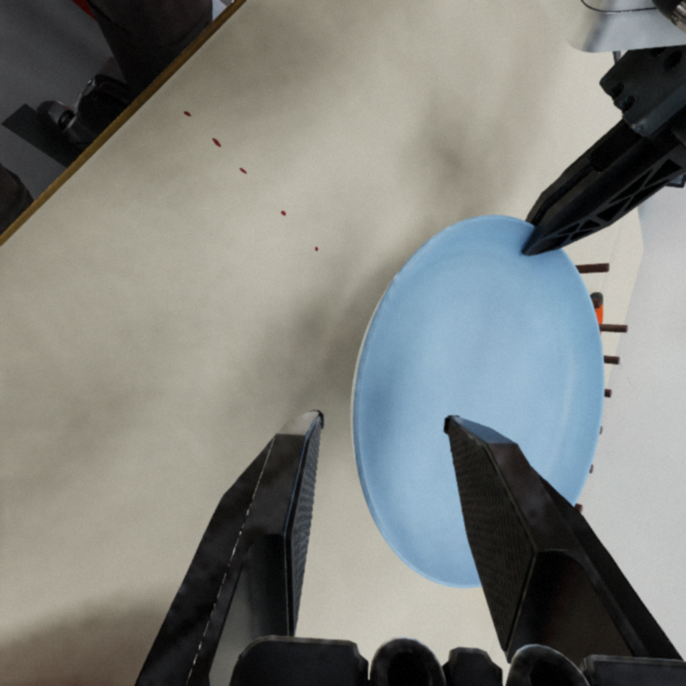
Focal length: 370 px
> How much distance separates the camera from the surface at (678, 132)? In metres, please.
About 0.134 meters.
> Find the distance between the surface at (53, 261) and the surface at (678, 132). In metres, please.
About 0.243 meters.
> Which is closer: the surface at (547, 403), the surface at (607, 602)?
The surface at (607, 602).
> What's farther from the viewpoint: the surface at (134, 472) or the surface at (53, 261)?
The surface at (134, 472).
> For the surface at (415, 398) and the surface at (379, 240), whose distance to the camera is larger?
The surface at (379, 240).
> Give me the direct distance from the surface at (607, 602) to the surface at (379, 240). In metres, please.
About 0.244 meters.
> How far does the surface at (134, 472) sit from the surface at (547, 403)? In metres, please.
About 0.249 meters.
